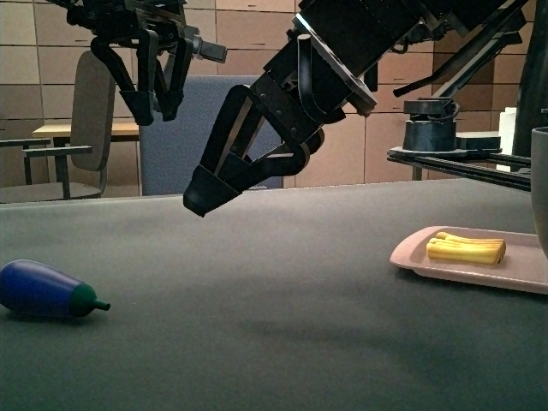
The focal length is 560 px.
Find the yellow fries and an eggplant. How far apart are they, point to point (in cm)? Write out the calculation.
Yellow fries: pixel (487, 252), depth ≈ 45.0 cm
Eggplant: pixel (45, 294), depth ≈ 34.6 cm
Difference across the image ≈ 31.4 cm
Depth difference = 45.0 - 34.6 = 10.4 cm
Distance = sqrt(difference across the image^2 + depth difference^2) = sqrt(31.4^2 + 10.4^2) = 33.1 cm
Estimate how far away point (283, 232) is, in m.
0.58
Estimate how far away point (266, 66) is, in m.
0.25
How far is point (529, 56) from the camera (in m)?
1.20
